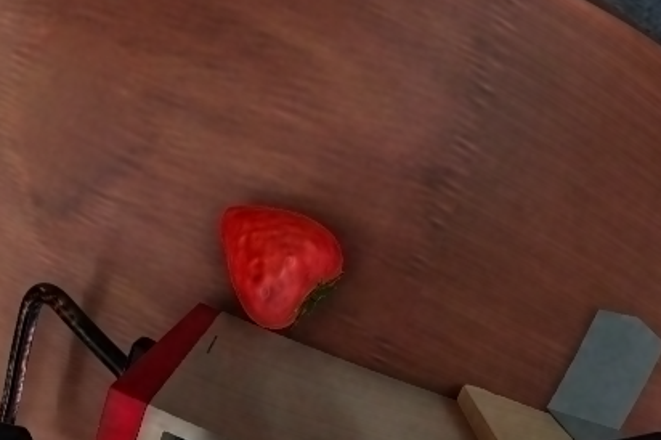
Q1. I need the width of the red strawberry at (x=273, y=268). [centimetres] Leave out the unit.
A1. 3.8

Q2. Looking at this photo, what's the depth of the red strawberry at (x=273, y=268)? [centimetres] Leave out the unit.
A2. 15.2

